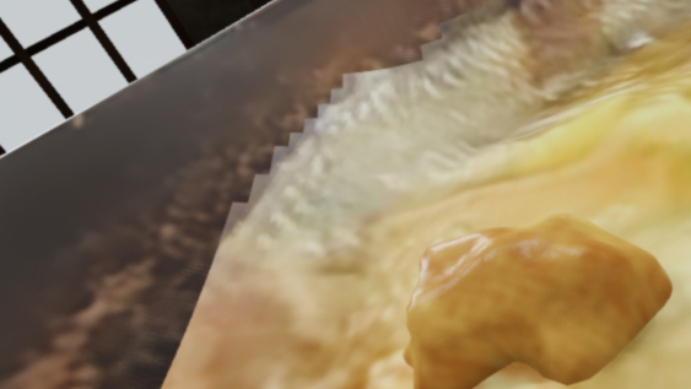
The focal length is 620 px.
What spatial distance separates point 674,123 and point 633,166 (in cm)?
2.3

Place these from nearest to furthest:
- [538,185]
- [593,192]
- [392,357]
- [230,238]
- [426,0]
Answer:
[392,357]
[593,192]
[538,185]
[230,238]
[426,0]

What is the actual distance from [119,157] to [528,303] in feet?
0.713

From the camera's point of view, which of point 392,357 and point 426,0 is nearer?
point 392,357

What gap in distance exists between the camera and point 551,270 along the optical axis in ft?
0.421

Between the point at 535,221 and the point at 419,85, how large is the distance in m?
0.193

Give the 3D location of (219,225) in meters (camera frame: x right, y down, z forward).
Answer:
(-0.052, 0.013, 0.263)

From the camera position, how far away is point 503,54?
0.329 metres

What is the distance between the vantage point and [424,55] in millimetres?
343

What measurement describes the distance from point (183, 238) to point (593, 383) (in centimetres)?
17.9

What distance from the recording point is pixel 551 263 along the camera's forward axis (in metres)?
0.129

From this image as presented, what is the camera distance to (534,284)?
0.130 meters

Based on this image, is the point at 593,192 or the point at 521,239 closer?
the point at 521,239

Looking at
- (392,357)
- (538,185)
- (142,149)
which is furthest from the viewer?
(142,149)

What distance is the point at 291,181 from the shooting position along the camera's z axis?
0.282 metres

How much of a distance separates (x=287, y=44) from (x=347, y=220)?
14.4cm

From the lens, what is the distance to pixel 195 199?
10.85 inches

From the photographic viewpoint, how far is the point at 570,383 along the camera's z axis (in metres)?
0.122

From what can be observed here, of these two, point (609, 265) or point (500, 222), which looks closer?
point (609, 265)

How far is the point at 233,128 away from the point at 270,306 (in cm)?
12.8

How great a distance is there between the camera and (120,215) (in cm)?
26.1

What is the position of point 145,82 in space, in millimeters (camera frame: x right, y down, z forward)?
(-101, -56, 332)

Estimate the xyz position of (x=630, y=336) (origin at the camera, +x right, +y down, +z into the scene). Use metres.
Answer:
(0.060, 0.030, 0.124)
